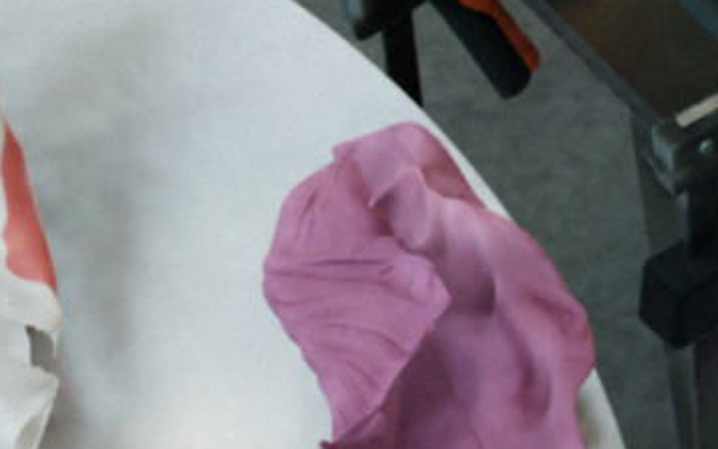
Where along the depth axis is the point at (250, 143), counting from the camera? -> 155 centimetres.
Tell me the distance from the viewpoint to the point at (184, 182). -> 154 centimetres.
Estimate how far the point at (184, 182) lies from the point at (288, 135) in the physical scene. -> 5 centimetres.
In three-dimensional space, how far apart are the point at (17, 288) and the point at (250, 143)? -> 14 centimetres.
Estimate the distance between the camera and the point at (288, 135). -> 155 centimetres.
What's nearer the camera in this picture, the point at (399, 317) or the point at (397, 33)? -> The point at (399, 317).
